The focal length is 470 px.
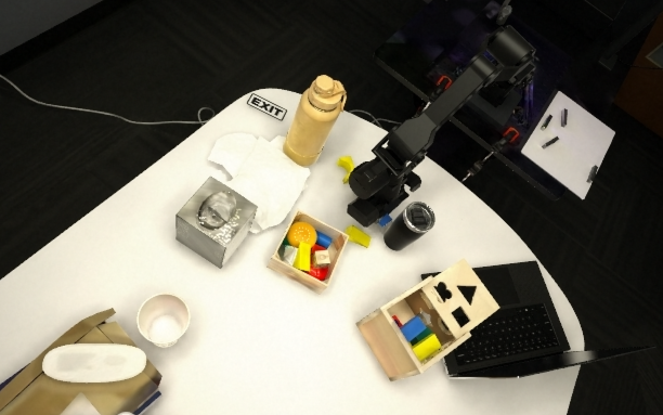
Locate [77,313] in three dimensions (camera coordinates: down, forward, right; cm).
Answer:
(19.7, 86.8, -47.2)

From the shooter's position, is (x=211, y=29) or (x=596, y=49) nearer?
(x=596, y=49)

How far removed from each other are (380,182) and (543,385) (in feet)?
2.068

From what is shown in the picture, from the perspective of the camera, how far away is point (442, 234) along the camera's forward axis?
1185mm

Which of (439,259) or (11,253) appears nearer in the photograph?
(439,259)

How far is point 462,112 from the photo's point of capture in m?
1.194

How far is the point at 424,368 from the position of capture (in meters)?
0.867

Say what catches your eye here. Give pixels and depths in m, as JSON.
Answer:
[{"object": "white board", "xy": [593, 139], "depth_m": 1.280}, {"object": "silver tissue box", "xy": [194, 230], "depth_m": 0.880}, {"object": "crumpled white sheet", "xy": [268, 169], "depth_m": 1.072}, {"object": "wooden shape sorter cube", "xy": [391, 342], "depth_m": 0.911}, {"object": "paper cup", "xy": [160, 328], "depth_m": 0.892}]

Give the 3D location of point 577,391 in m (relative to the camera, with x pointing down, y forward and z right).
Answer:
(0.742, 1.900, 0.993)

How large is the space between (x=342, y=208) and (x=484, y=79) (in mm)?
459

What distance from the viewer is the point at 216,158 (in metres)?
1.060

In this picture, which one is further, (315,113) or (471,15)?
(471,15)

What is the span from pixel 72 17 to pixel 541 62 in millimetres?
1742

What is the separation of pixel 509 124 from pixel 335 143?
1.480 ft

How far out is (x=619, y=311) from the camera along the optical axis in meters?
2.140

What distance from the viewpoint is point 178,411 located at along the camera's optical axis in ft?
2.782

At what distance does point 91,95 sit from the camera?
1.838 metres

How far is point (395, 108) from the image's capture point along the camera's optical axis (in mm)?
2283
